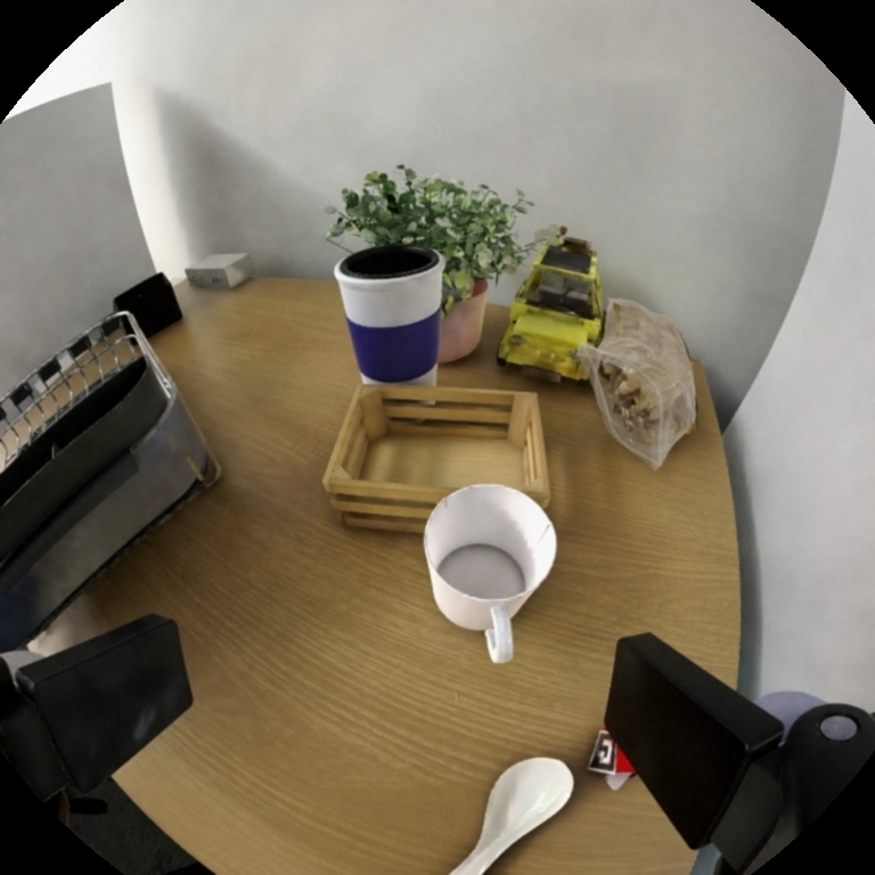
Input: How wide does the hand have to open to take the white tumbler, in meters?
Output: 0.078 m
Input: Report the point-to-point distance between the wooden container at (440, 466) and the clear plastic bag at (635, 394). Report lengths in meters.
Output: 0.182 m
Input: Can you tell me which is farther away, the dish rack at (117, 528) or the dark grey utensil holder?
Output: the dish rack
Input: The clear plastic bag or the yellow toy: which one is nearer the camera?
Output: the clear plastic bag
Input: the depth at the white tumbler, in meters?
Output: 0.246 m
Input: the white mug vs the potted plant at (464, 276), which is further away
Output: the potted plant
